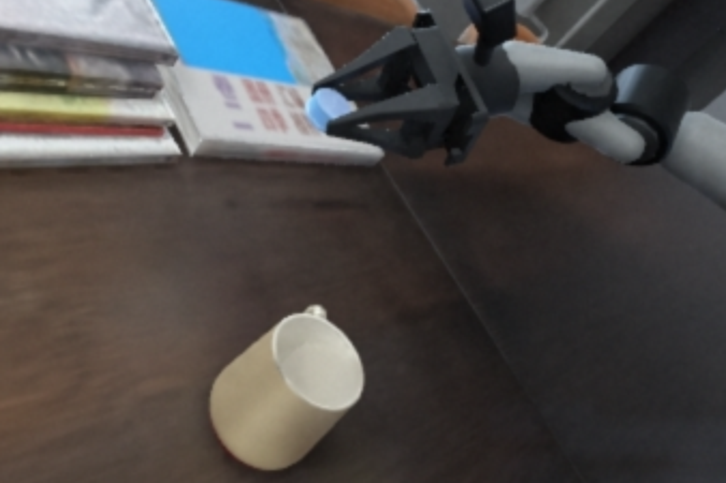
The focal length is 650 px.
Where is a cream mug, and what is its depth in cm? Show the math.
Location: (263, 426)
Edge pixels: (227, 448), (343, 332)
Size in pixels = √((343 − 227)² + (448 − 332)²) = 164 px
Physical size ≈ 11.9 cm
Distance = focal length × physical size / size in pixels = 650 × 11.9 / 164 = 47.2 cm
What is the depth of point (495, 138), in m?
1.264
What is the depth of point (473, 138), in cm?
46.2
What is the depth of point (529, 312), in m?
0.908
